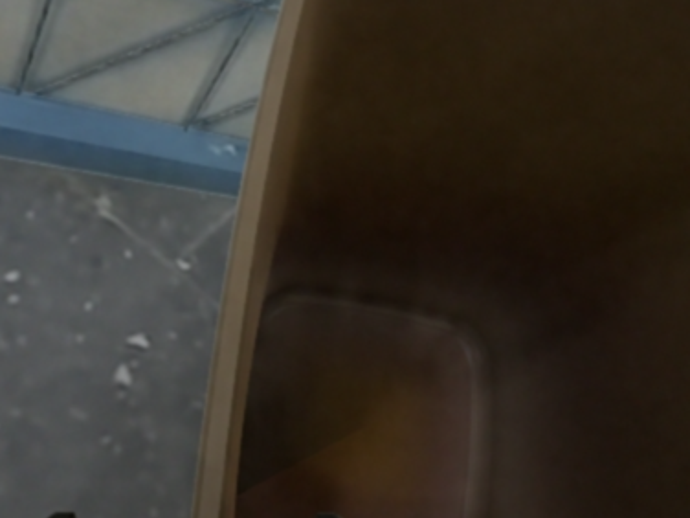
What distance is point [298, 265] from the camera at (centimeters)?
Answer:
33.9 centimeters
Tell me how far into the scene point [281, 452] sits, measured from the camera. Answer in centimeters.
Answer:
35.3 centimeters
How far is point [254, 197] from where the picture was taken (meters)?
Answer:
0.102 meters
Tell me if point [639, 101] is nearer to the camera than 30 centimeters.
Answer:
Yes
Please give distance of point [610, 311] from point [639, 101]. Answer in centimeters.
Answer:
11.6 centimeters
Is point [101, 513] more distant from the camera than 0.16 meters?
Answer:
Yes
